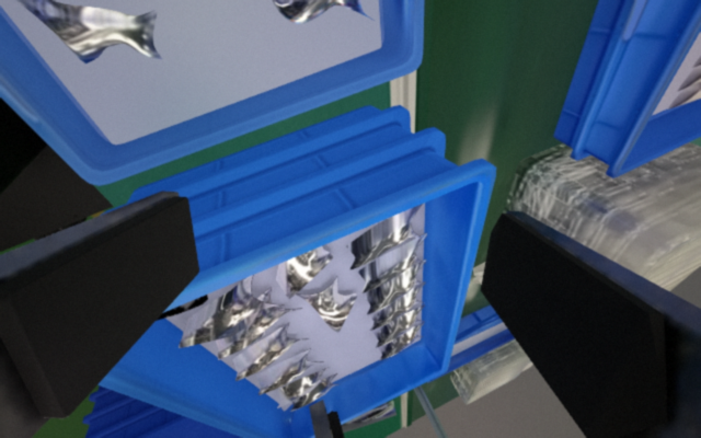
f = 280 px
Specify the displacement of the fingertips to point x=151, y=124, resolved along the gripper's left-right, up-down and forward-back axes. Give it in meters. Number only. Positive means right and up and forward. -> -0.216, +0.018, +0.258
Measure how far point x=334, y=45 sits above or below the gripper's centerline in the wrist view. Give it in meters. Number only. Positive means up. -> +0.103
Forward gap along the approach axis between gripper tips and point x=257, y=268 (meters)? Number only. -> 0.115
From the wrist camera, does point x=334, y=45 show up left or right of the gripper? -> left
Tell me the sideways distance I'd have to cover to line up with point x=257, y=268. Give it in meters. Number only. Positive means right. -> -0.067
